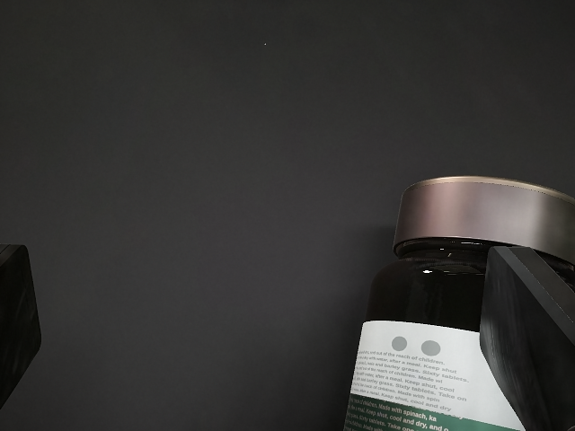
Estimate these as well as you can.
Input: what is distance between the spot at (391,117) and the spot at (415,19)
Answer in cm.
Output: about 4.4 centimeters
Input: distance camera the spot at (391,117)
Answer in cm.
Output: about 23.1 centimeters
Input: How much distance separates the camera from the spot at (444,57)? Answer in cm.
Output: about 23.7 centimeters
Input: depth of the spot at (149,44)
Answer in cm.
Output: about 24.2 centimeters
Input: How much distance separates the camera from the spot at (39,259)? Answer in cm.
Output: about 22.0 centimeters
Input: I'd like the distance from the camera to the spot at (415,19). Answer in cm.
Output: about 24.2 centimeters
